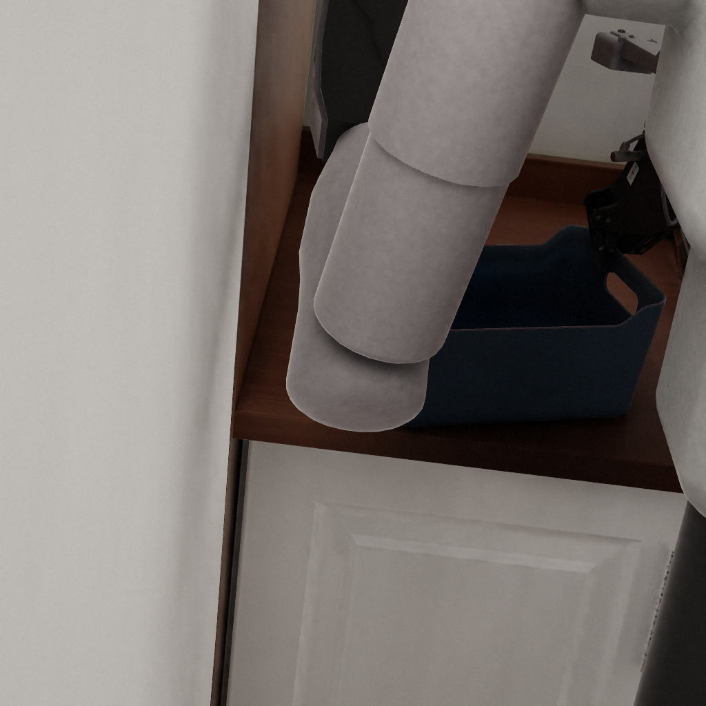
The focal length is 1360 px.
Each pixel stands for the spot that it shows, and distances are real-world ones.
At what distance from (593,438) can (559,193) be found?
552mm

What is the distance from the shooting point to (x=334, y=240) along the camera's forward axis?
79.8 cm

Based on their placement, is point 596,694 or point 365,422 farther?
point 596,694

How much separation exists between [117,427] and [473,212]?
0.916 ft

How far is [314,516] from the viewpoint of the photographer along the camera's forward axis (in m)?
1.167

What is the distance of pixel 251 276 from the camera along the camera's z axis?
1.113 meters

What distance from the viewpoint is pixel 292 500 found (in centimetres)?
116.1

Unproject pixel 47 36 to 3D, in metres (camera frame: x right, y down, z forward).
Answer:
(-0.083, -0.086, 0.369)

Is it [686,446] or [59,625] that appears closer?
[59,625]

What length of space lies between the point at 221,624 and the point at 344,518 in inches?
6.27

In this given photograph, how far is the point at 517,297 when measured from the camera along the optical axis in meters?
1.254

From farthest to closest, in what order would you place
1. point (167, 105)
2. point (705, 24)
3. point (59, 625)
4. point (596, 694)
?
1. point (596, 694)
2. point (705, 24)
3. point (167, 105)
4. point (59, 625)

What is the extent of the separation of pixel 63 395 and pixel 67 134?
0.283ft

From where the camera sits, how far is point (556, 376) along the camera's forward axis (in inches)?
43.65

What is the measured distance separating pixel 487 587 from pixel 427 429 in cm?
17.8

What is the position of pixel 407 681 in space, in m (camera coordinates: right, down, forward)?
(0.049, 0.299, 1.242)

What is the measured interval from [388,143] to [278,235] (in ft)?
2.200

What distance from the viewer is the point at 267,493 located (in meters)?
1.159

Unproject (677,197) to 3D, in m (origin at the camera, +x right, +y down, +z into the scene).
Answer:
(0.164, -0.078, 0.689)

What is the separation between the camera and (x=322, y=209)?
34.20 inches

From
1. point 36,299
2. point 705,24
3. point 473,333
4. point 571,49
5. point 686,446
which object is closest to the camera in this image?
point 36,299

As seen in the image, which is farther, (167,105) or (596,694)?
(596,694)

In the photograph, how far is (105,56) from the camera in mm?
446
